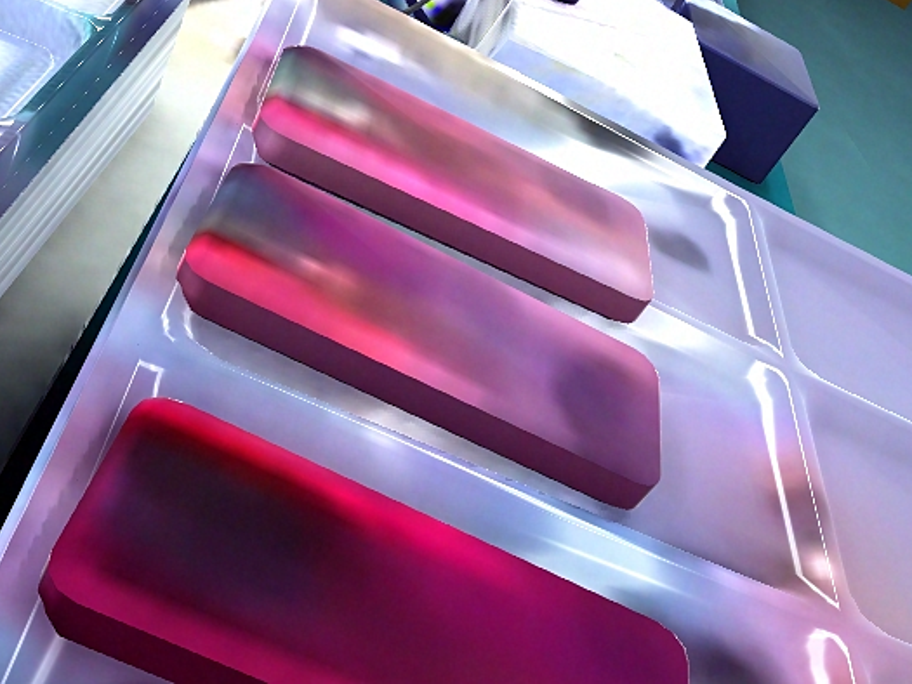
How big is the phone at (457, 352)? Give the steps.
True size ≈ 11.5 cm
Opposite edges: (199, 224), (661, 454)
Apparent size = √((661 − 199)² + (454 − 224)²) = 516 px
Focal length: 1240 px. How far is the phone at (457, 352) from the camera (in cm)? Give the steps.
Distance from the camera = focal length × true size / apparent size = 1240 × 11.5 / 516 = 27.6 cm
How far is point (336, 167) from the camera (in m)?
0.314
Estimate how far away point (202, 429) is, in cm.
22.1
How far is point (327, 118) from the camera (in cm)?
32.0
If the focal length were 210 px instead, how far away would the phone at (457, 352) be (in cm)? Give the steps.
Distance from the camera = focal length × true size / apparent size = 210 × 11.5 / 516 = 4.7 cm
